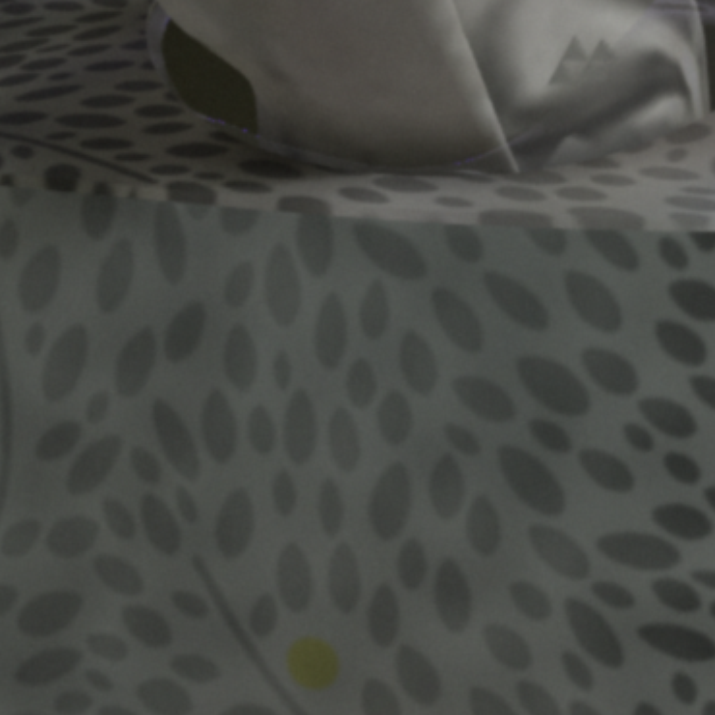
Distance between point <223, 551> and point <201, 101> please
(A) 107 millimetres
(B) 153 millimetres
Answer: A
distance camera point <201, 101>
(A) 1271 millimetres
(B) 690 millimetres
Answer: B
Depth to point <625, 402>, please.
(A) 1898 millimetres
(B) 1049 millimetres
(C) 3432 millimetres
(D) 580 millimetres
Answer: D
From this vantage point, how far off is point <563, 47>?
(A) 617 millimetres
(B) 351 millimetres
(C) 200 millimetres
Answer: A
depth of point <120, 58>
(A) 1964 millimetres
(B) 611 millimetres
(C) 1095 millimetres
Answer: B
